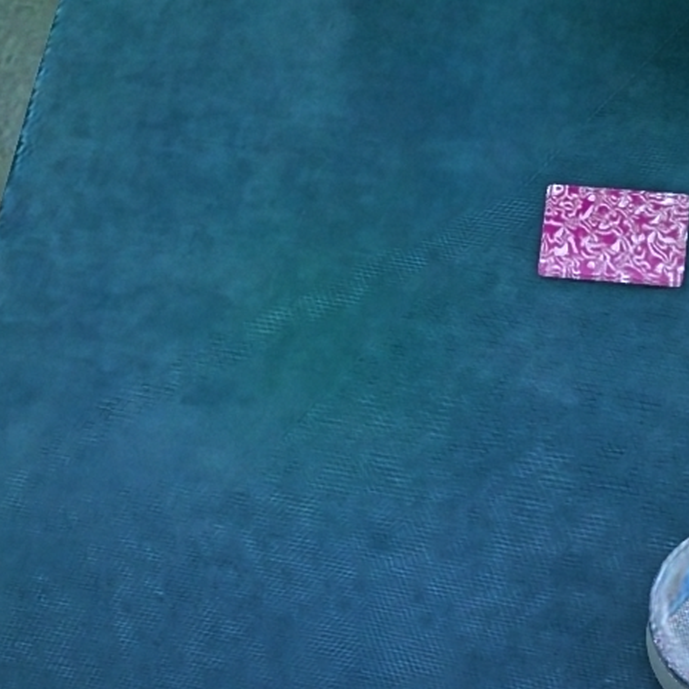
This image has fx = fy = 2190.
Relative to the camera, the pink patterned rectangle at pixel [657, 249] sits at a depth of 132 cm.
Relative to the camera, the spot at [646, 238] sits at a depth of 133 cm.
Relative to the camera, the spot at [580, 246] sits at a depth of 133 cm.
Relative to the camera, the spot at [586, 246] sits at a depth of 133 cm.
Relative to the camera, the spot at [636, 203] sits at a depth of 134 cm.
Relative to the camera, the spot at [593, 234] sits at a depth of 133 cm.
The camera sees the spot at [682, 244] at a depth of 132 cm.
